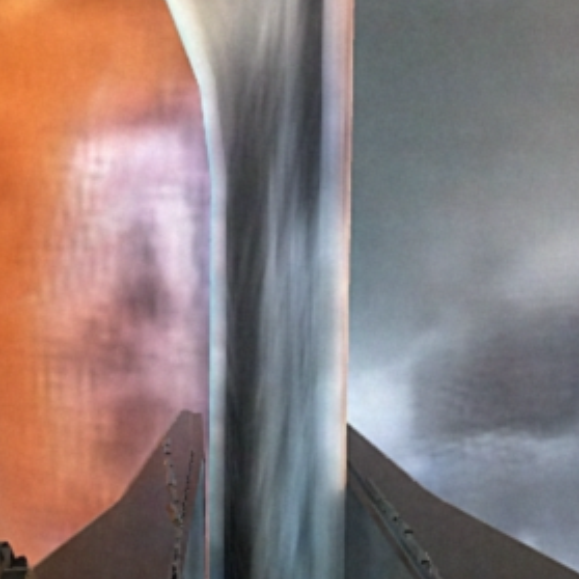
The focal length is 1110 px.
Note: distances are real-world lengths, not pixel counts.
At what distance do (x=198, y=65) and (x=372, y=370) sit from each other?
0.645ft

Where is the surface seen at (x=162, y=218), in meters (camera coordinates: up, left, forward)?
(0.010, 0.018, 0.156)

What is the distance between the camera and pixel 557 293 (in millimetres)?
274

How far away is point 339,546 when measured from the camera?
95 mm

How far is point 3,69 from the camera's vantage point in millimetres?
157

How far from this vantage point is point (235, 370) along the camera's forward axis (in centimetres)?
9.2

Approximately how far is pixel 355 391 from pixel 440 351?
0.076 feet

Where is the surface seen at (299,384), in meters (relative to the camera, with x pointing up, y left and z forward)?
(-0.008, -0.001, 0.091)

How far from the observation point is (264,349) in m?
0.09

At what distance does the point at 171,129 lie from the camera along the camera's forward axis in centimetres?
15.4

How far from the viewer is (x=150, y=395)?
0.528 ft

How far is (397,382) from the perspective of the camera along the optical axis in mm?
281

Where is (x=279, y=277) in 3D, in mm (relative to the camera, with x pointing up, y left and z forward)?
(1, 1, 90)

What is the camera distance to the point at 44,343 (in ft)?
0.54
